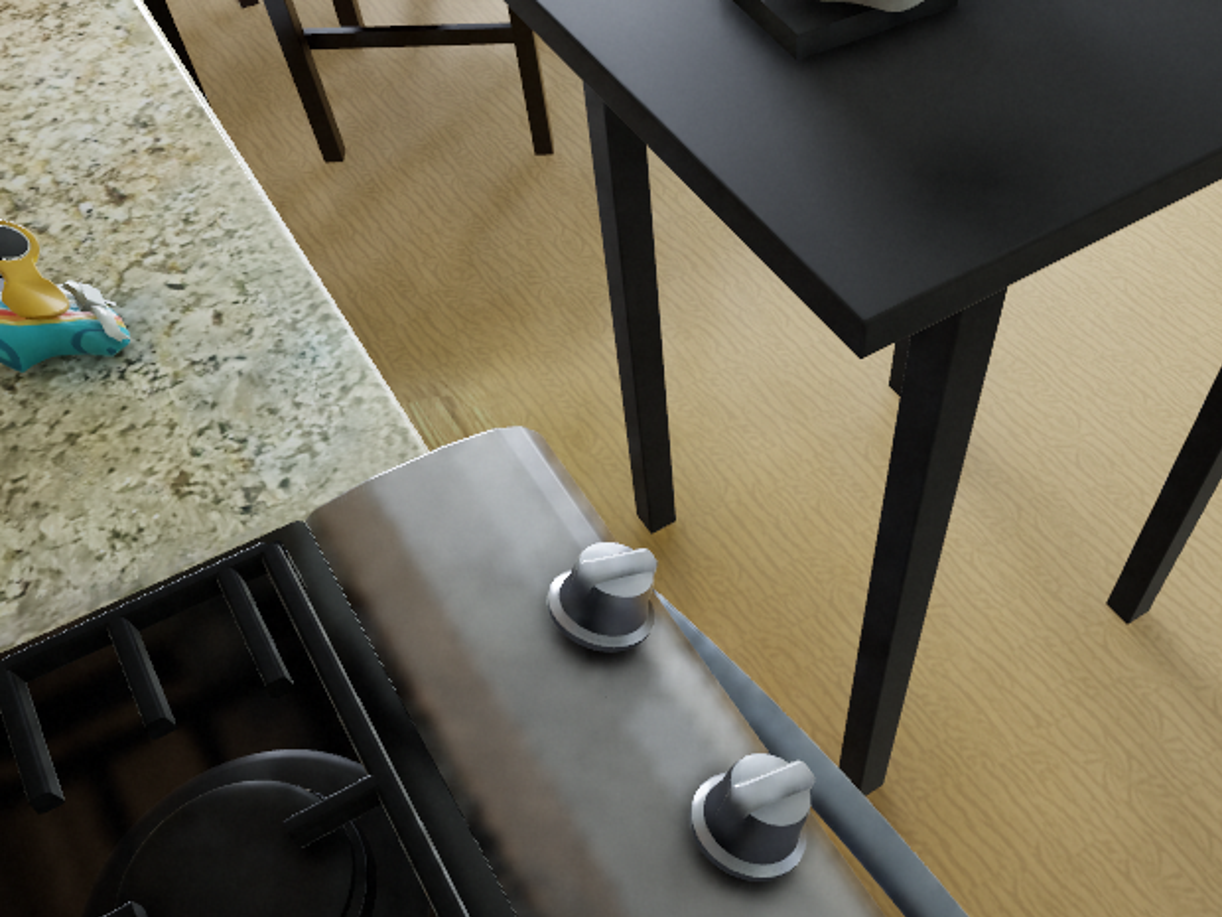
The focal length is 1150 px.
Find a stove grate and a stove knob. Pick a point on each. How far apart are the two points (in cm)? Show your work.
Stove grate: pixel (332, 813), depth ≈ 43.1 cm
Stove knob: pixel (736, 821), depth ≈ 43.4 cm
Offset in the image plane ≈ 15.2 cm
Depth offset = 43.4 - 43.1 = 0.3 cm
Straight-line distance = sqrt(offset in the image plane^2 + depth offset^2) = sqrt(15.2^2 + 0.3^2) = 15.2 cm
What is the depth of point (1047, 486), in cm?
173.9
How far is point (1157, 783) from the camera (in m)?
1.468
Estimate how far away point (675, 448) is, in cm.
177.3
